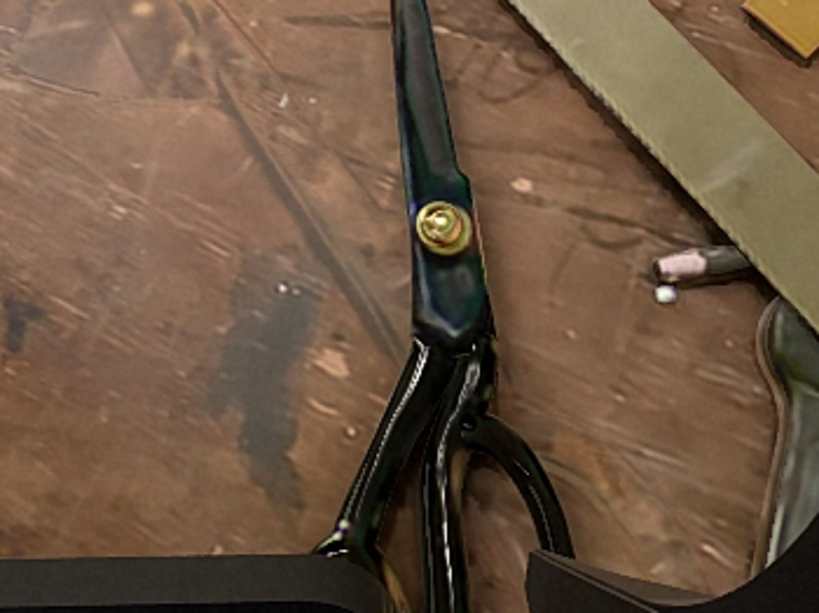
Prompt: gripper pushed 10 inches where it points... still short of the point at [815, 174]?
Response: No.

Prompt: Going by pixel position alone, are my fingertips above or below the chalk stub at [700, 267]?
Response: Below.

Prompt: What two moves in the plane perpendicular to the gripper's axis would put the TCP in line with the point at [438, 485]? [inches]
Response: 0.7 inches right, then 0.7 inches down.

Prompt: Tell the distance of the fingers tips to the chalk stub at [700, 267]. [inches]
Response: ~5.4 inches.

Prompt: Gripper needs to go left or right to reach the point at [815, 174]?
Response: Right.

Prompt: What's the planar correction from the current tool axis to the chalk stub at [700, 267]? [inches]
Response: 4.0 inches right, then 0.9 inches up.

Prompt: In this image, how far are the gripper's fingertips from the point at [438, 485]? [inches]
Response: ~1.9 inches.

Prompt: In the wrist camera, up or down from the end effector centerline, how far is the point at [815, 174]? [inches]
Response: 1.8 inches up.

